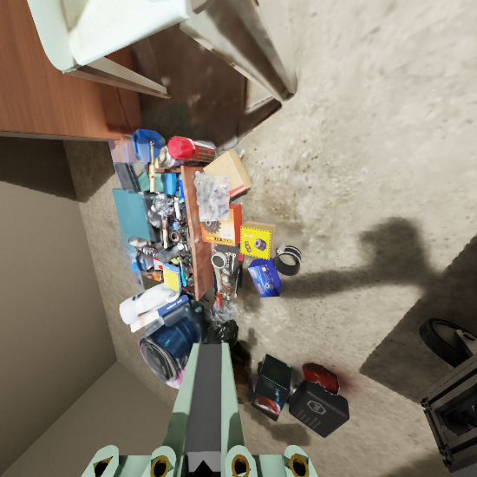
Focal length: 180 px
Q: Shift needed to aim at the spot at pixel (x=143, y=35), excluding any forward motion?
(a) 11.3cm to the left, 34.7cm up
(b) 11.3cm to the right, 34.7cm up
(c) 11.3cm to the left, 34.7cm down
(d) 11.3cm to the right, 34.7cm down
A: (a) 11.3cm to the left, 34.7cm up
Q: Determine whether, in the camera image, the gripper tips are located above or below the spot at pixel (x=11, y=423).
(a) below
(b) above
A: (b) above
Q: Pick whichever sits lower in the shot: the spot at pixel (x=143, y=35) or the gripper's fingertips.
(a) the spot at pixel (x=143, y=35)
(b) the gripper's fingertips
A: (b) the gripper's fingertips
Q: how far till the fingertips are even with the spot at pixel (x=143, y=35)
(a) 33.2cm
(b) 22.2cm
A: (b) 22.2cm
